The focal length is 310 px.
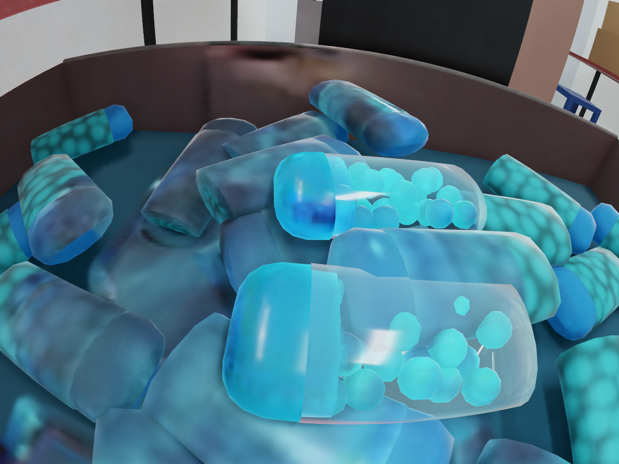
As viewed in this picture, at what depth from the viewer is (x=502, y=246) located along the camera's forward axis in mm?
81

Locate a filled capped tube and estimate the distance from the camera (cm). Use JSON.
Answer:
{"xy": [421, 324], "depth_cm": 5.8}

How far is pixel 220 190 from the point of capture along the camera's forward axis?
10.2cm

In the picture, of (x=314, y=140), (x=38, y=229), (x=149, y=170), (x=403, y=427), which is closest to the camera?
(x=403, y=427)

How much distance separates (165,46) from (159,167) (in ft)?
0.267

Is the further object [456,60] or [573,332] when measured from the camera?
[456,60]

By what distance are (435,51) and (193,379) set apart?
223mm

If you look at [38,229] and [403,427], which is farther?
[38,229]

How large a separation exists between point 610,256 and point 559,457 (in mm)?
123

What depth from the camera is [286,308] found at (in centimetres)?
5.8

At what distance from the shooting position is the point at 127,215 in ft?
0.469

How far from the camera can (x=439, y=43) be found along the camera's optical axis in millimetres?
172

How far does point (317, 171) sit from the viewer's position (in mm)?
92

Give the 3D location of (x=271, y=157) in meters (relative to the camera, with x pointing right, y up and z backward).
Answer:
(-0.015, 0.029, -0.119)

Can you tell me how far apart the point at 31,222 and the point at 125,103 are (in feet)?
0.478

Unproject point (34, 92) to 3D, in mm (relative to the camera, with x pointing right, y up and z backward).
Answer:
(-194, 98, -145)

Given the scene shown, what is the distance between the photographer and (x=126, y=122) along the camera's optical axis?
0.529ft

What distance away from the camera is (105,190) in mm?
154
